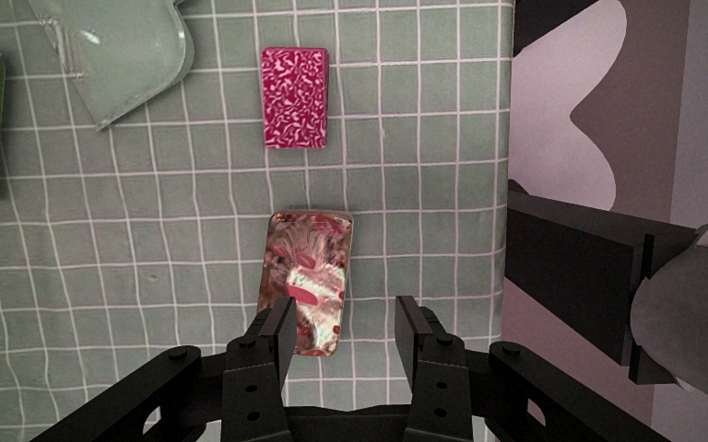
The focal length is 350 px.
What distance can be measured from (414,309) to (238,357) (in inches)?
2.60

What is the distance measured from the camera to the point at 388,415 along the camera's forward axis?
78 millimetres

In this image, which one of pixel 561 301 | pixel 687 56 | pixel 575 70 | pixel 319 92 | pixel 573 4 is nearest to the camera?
pixel 319 92

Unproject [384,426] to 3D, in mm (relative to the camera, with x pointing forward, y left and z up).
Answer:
(74, -7, -44)

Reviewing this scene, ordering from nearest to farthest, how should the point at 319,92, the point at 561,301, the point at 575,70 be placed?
1. the point at 319,92
2. the point at 561,301
3. the point at 575,70

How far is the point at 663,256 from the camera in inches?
14.28

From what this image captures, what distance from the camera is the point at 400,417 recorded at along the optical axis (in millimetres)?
77

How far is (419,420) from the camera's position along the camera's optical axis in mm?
68

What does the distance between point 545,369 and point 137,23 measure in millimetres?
411

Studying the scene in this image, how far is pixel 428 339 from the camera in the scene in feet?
0.36

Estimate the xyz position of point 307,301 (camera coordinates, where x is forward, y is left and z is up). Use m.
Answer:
(0.341, 0.045, -0.079)

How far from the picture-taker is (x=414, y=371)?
0.385ft

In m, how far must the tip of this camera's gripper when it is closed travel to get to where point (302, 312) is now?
0.21

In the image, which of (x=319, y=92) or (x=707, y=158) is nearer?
(x=319, y=92)

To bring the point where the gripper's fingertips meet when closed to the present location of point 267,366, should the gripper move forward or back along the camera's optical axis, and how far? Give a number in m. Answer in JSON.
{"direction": "back", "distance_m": 0.062}

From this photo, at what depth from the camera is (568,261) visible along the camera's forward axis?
19.28 inches

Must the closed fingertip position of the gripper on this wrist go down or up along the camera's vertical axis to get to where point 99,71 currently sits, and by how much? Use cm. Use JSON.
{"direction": "up", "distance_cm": 18.6}

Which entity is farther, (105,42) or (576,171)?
(576,171)

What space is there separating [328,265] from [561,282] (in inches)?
14.62

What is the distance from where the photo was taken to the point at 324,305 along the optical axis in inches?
13.45

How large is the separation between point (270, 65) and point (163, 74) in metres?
0.11

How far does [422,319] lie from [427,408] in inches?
2.18

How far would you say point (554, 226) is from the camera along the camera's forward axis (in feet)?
1.71

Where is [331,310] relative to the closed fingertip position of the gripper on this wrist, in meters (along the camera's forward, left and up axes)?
(0.195, 0.019, -0.045)

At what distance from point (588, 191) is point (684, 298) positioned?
0.69 m

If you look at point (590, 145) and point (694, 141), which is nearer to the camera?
point (590, 145)

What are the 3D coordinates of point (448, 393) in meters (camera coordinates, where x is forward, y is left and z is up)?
(0.076, -0.021, -0.038)
